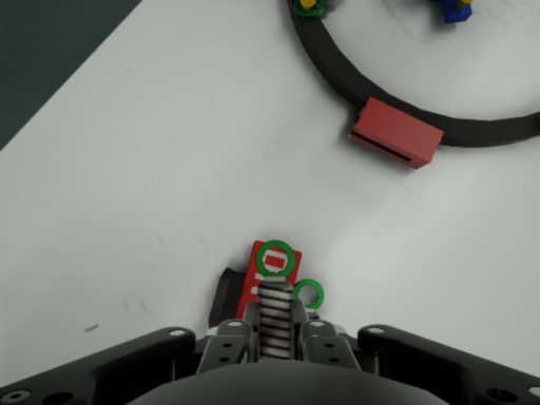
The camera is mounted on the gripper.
The spring at (x=275, y=344) and the ring at (x=384, y=134): distance (inches)? No need to be exact. Answer in JSON.
Answer: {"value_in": 5}
how far away is the point at (x=510, y=66) from the camera in this shot
(in inches) No need to be exact. Answer in JSON.
Answer: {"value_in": 9}
Measure how far the point at (x=71, y=157) and the point at (x=218, y=198) are from each other. (in inches) No need to be exact. Answer in JSON.
Answer: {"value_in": 4}
At what distance from the camera does the ring at (x=384, y=134) appear (inches)? No need to be exact. Answer in JSON.
Answer: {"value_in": 8}
